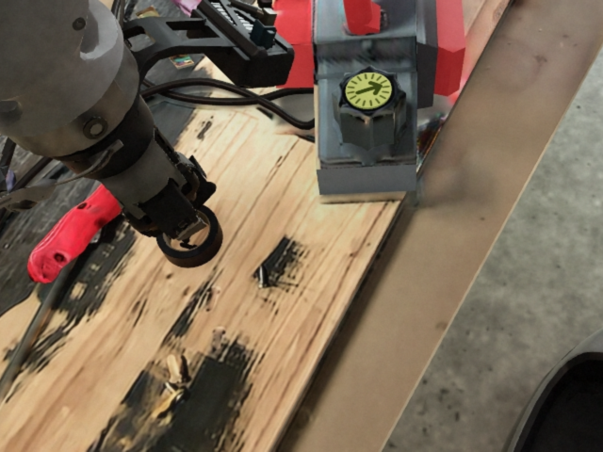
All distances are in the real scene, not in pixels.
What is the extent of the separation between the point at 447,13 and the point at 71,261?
1.136 ft

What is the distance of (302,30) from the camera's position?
475mm

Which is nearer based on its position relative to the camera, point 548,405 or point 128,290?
point 128,290

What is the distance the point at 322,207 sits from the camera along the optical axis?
50.4 centimetres

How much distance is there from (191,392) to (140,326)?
0.065 meters

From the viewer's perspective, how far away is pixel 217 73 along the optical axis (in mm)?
587

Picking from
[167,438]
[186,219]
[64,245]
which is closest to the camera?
[186,219]

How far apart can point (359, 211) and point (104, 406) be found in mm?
231

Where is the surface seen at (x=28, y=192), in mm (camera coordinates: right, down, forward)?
(-135, -17, 323)

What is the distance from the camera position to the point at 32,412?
17.81 inches

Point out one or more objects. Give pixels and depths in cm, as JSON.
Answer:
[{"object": "black power cord", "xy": [265, 98], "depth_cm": 55.8}, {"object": "black tape roll", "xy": [216, 233], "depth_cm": 48.5}]

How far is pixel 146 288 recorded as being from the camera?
489mm

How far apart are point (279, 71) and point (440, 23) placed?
16.1 centimetres

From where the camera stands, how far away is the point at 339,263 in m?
0.479

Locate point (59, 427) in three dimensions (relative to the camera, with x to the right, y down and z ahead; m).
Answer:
(-0.165, 0.138, 0.445)

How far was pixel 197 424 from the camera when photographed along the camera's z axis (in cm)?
43.4

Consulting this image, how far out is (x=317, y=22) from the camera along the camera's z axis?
1.565ft

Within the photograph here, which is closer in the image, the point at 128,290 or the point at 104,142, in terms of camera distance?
the point at 104,142
